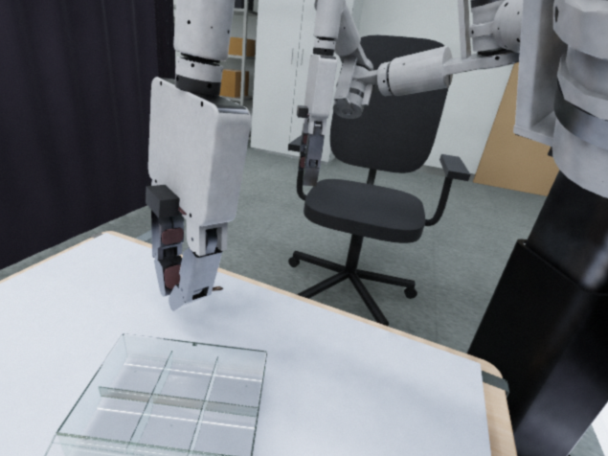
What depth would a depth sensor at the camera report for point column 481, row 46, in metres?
0.733
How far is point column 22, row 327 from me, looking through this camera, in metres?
0.445
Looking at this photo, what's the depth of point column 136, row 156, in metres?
2.001
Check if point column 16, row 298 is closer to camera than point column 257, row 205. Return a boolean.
true
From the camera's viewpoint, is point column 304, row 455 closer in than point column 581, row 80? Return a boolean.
false
